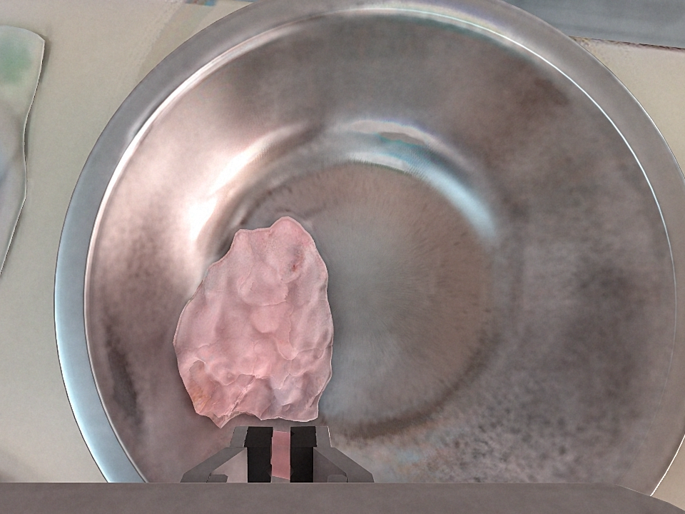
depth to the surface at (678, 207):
19.4 centimetres
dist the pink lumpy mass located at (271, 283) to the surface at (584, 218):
16.8 centimetres
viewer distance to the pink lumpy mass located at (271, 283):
23.4 centimetres
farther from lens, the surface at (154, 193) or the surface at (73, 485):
the surface at (154, 193)
